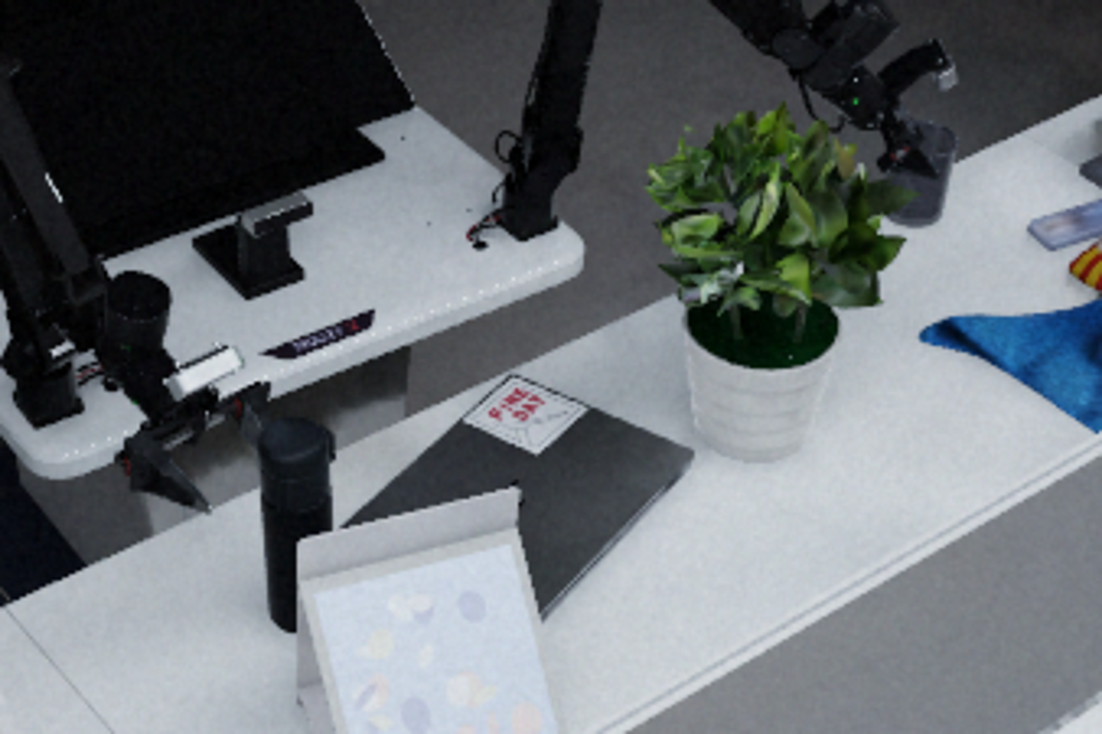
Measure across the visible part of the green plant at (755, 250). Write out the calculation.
True size ≈ 28.0 cm
Endpoints: (687, 376), (825, 124)
Size in pixels = √((825 - 687)² + (376 - 124)²) = 287 px
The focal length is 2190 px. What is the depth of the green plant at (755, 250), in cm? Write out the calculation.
Distance = focal length · true size / size in pixels = 2190 · 28.0 / 287 = 213.7 cm
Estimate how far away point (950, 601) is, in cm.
168.4
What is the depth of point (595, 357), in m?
2.359
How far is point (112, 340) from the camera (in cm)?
202.6
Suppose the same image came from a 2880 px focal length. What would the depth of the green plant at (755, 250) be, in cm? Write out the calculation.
Distance = focal length · true size / size in pixels = 2880 · 28.0 / 287 = 281.0 cm
